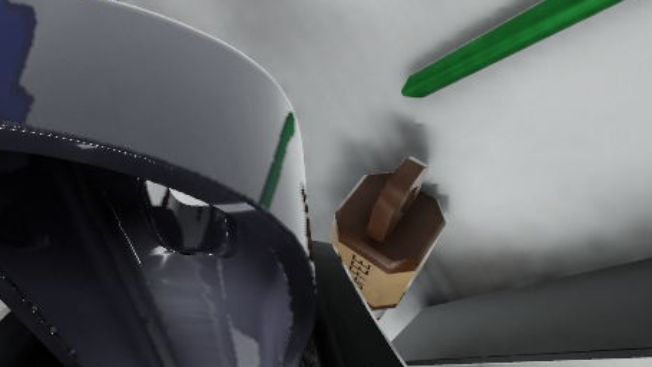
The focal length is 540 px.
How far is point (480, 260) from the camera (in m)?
0.24
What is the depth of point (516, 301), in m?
0.23
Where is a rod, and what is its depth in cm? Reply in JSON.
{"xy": [579, 6], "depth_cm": 12.8}
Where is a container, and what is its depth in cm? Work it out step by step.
Pixel: (390, 242)
Edge pixels: (342, 202), (426, 259)
Size in pixels = √((426 − 342)² + (259 − 202)²) = 102 px
Physical size ≈ 4.2 cm
Depth = focal length × physical size ÷ size in pixels = 540 × 4.2 ÷ 102 = 22.2 cm
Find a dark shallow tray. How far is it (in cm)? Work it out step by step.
Pixel: (40, 165)
Edge pixels: (13, 312), (279, 84)
Size in pixels = √((279 − 13)² + (312 − 84)²) = 350 px
Physical size ≈ 3.3 cm
Depth = focal length × physical size ÷ size in pixels = 540 × 3.3 ÷ 350 = 5.1 cm
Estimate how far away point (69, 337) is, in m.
0.06
